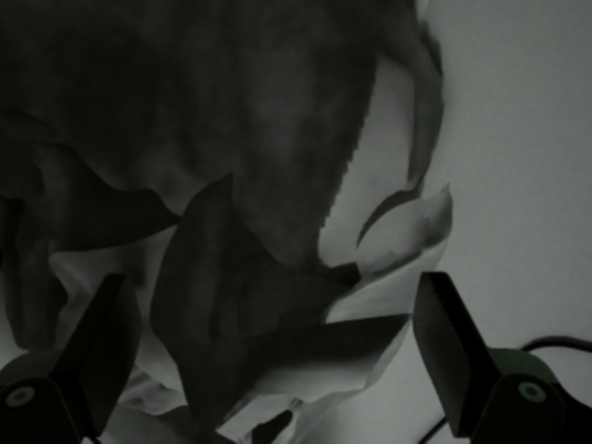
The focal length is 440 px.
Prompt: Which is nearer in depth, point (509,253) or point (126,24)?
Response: The nearer one is point (126,24).

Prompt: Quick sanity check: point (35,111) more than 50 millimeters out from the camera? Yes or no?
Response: Yes

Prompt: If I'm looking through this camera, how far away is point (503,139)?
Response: I'd estimate 210 millimeters.

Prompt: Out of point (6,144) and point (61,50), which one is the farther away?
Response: Point (6,144), it's more distant.

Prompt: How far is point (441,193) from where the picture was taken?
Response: I'd estimate 166 millimeters.

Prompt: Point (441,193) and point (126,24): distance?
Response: Close to 120 millimeters.

